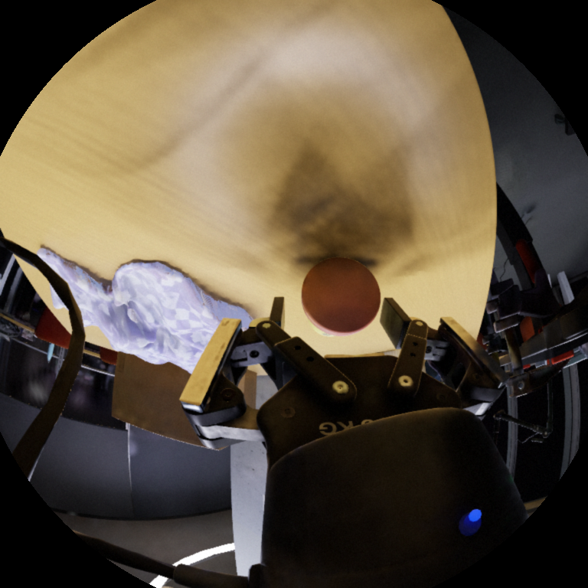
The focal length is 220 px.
the point at [199, 152] z-depth	0.074m
d_depth(the point at [253, 375], the point at [473, 312])	0.617m
the point at [106, 242] distance from viewpoint	0.122m
nearer to lens (the point at [317, 119] / the point at [530, 308])	The point at [317, 119]
the point at [285, 194] camera range	0.098m
distance from the point at [253, 375] to the point at [473, 312]	0.805m
